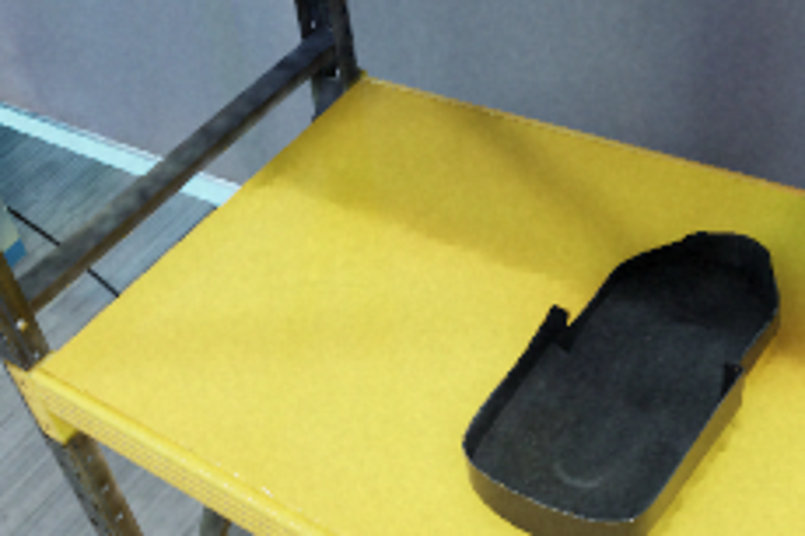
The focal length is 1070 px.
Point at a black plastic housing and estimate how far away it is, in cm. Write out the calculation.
Pixel: (575, 387)
Opposite edges: (544, 319), (715, 440)
Apparent size = √((715 - 544)² + (440 - 319)²) = 209 px
Physical size ≈ 15.5 cm
Depth = focal length · physical size / apparent size = 1070 · 15.5 / 209 = 79.4 cm
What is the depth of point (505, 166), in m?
1.002
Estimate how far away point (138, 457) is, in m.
0.890
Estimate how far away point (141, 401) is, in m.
0.885
